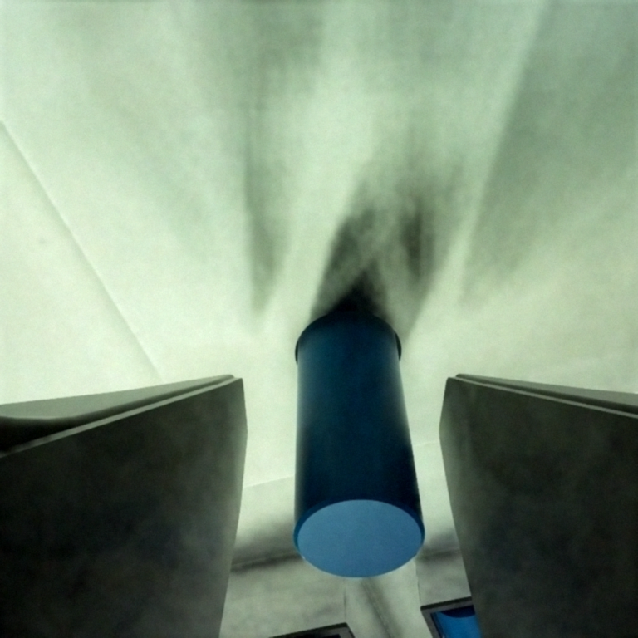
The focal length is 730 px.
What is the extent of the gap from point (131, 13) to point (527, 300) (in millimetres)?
68

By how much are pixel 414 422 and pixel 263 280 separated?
0.038 meters

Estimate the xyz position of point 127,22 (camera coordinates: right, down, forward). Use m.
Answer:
(-0.023, -0.035, 0.088)

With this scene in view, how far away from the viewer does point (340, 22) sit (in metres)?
0.088

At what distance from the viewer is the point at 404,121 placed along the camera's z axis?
9.5 cm

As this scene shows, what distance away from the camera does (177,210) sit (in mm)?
102

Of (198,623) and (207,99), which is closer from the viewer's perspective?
(198,623)

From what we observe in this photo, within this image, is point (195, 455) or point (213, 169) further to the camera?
point (213, 169)

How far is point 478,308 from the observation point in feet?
0.368

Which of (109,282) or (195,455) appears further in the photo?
(109,282)

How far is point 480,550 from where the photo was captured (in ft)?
0.272

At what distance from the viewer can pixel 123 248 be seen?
10.6 centimetres

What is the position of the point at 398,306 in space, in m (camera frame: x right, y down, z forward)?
(0.012, -0.002, 0.112)

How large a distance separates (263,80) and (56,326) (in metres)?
0.064

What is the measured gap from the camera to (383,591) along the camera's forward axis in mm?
178

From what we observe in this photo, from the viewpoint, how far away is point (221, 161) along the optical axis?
0.098 meters

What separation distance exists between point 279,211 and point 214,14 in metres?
0.027
